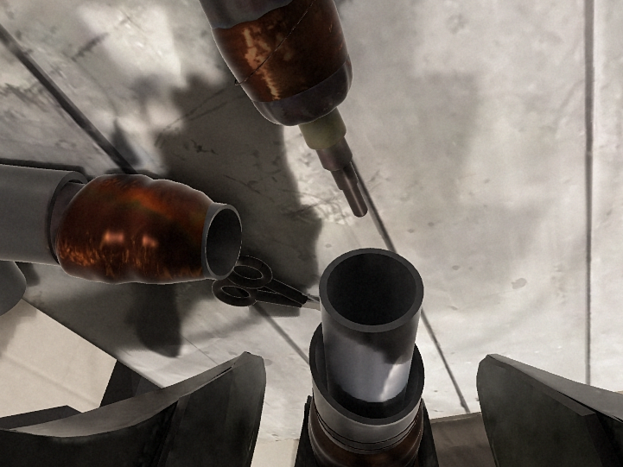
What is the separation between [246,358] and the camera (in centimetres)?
11.7

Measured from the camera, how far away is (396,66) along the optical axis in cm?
15.8

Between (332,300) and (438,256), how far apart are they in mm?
130

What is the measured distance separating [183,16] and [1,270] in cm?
14.9

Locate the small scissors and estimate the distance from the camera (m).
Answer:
[288,294], 0.249 m

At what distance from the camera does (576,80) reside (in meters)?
0.156

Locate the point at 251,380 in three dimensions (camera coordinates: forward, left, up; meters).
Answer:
(0.116, 0.015, -0.036)

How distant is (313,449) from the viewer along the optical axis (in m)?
0.152

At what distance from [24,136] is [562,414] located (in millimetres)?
204

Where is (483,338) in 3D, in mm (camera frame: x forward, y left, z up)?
(286, -111, -68)

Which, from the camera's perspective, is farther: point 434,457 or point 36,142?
point 36,142

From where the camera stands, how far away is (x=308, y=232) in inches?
8.73

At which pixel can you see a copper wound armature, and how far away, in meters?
[271, 30], 0.117 meters

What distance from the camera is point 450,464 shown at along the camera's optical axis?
54.82 inches

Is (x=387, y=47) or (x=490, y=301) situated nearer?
(x=387, y=47)

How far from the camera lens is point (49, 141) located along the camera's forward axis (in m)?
0.191

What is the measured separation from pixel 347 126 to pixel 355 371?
0.101m

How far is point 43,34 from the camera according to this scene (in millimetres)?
160

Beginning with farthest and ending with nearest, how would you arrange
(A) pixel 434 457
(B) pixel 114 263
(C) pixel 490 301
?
(C) pixel 490 301 → (B) pixel 114 263 → (A) pixel 434 457
